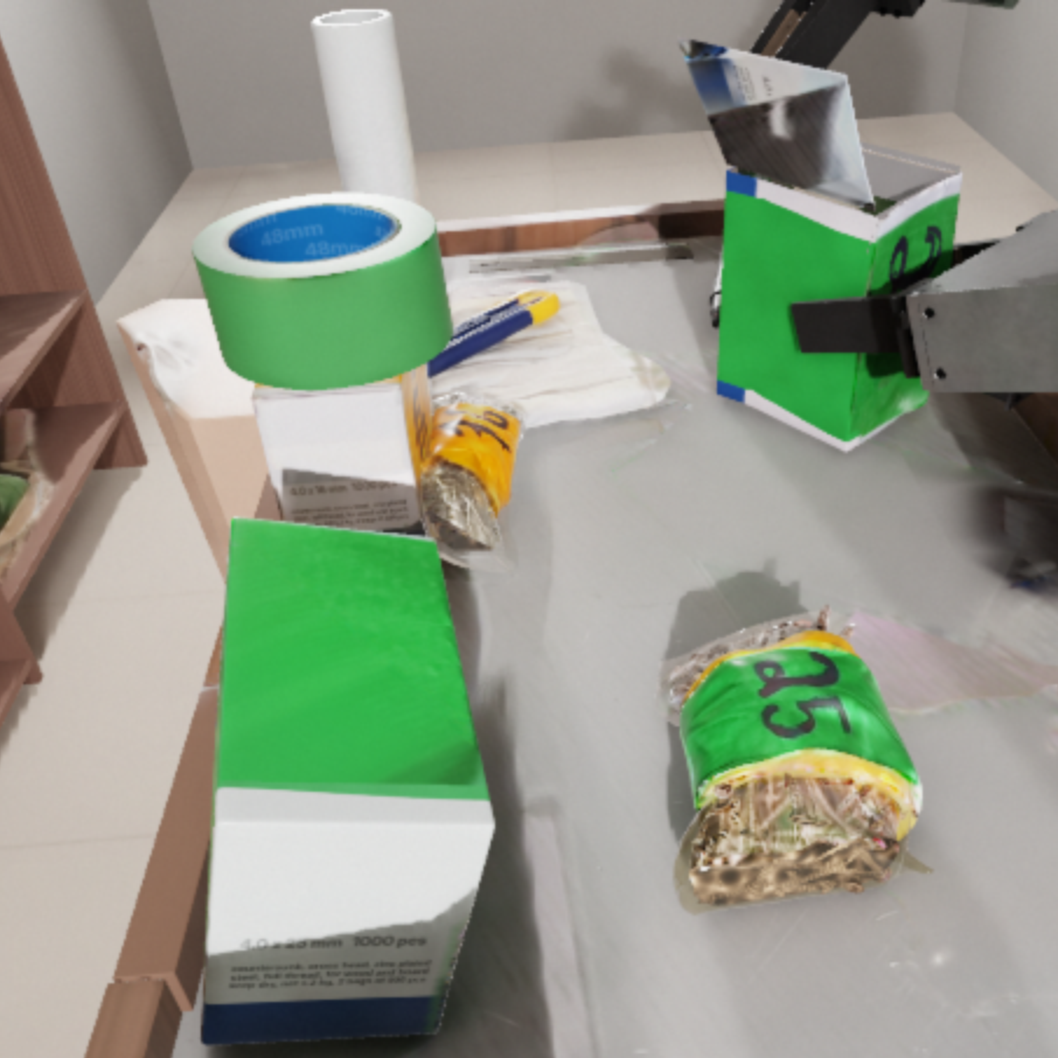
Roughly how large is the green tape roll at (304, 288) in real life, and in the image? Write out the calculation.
Physical size ≈ 10.0 cm
Edge pixels: (210, 311), (443, 271)
Size in the image = √((443 − 210)² + (311 − 271)²) = 236 px
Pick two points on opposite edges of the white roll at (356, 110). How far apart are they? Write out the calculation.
Physical size ≈ 4.9 cm
Edge pixels: (327, 115), (406, 104)
Size in the image = √((406 − 327)² + (115 − 104)²) = 80 px
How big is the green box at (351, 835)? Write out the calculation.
Physical size ≈ 15.6 cm
Edge pixels: (342, 1038), (366, 530)
Size in the image = √((366 − 342)² + (1038 − 530)²) = 509 px
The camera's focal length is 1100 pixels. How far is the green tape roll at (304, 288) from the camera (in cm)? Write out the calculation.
Distance = focal length × physical size / size in the image = 1100 × 10.0 / 236 = 46.6 cm
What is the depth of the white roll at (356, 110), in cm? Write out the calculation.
Distance = focal length × physical size / size in the image = 1100 × 4.9 / 80 = 67.4 cm
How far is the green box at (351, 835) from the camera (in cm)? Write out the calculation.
Distance = focal length × physical size / size in the image = 1100 × 15.6 / 509 = 33.7 cm
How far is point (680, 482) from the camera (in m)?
0.569
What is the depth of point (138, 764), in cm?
180.1
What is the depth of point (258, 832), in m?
0.264
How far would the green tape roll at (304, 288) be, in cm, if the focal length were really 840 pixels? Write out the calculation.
Distance = focal length × physical size / size in the image = 840 × 10.0 / 236 = 35.6 cm
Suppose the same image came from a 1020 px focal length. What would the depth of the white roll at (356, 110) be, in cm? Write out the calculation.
Distance = focal length × physical size / size in the image = 1020 × 4.9 / 80 = 62.5 cm
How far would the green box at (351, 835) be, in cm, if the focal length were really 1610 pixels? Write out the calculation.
Distance = focal length × physical size / size in the image = 1610 × 15.6 / 509 = 49.3 cm
